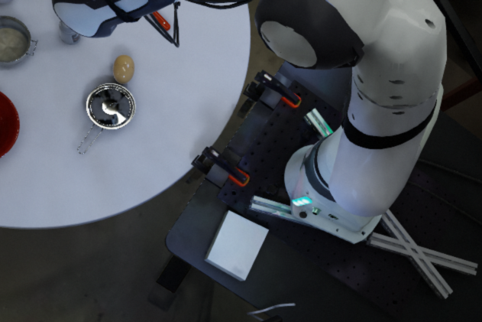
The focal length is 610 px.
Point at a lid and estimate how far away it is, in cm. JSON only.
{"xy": [113, 98], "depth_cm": 128.8}
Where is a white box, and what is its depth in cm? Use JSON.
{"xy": [238, 233], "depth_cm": 118.1}
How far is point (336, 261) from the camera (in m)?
1.25
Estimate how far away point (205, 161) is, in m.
1.26
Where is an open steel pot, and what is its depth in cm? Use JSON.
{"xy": [16, 51], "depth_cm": 127.6}
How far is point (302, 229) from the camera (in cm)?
124.7
